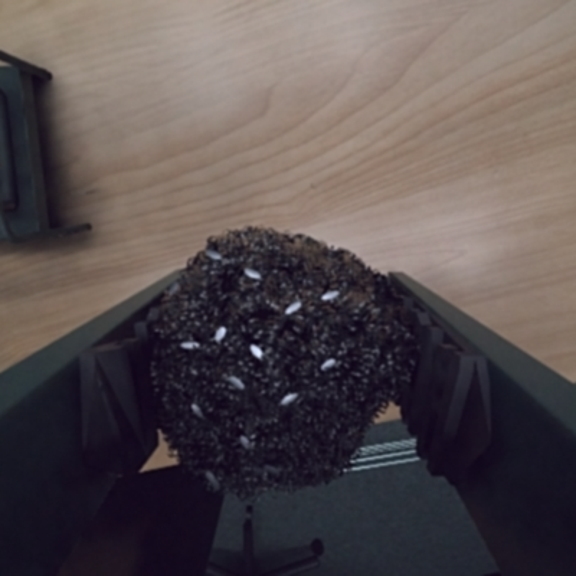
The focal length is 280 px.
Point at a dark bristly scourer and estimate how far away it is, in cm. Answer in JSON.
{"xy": [285, 396], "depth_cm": 4.1}
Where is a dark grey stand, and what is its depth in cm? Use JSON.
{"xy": [18, 82], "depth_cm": 15.8}
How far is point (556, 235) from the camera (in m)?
0.192
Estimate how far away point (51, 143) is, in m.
0.181
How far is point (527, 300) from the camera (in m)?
0.208
